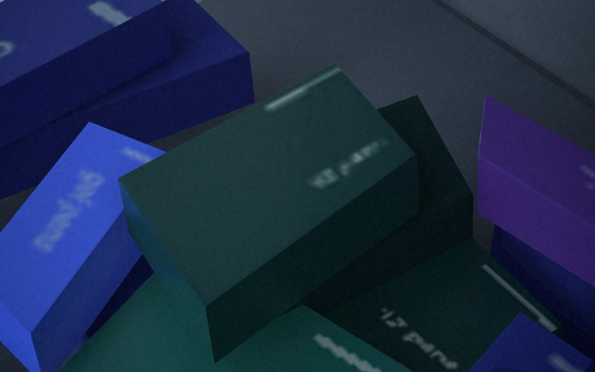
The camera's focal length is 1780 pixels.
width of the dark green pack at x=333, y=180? 6.4 cm
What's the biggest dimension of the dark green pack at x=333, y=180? 9.1 cm
